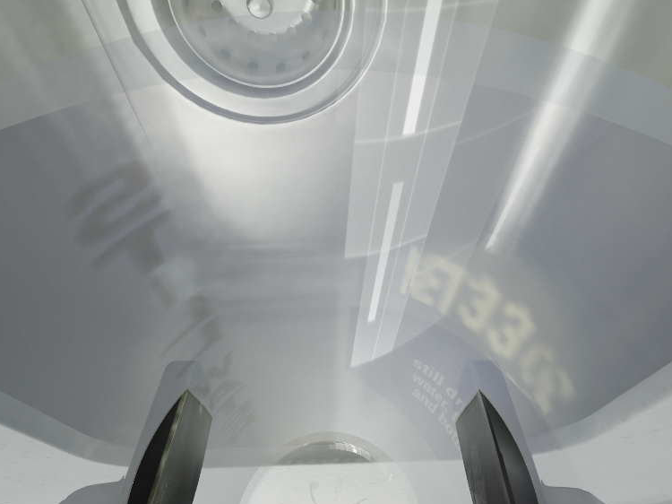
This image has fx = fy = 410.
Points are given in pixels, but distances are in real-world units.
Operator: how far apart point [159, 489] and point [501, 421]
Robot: Roughly 6.6 cm.
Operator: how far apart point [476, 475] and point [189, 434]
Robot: Roughly 6.2 cm.
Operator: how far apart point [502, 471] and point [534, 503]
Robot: Roughly 0.7 cm.
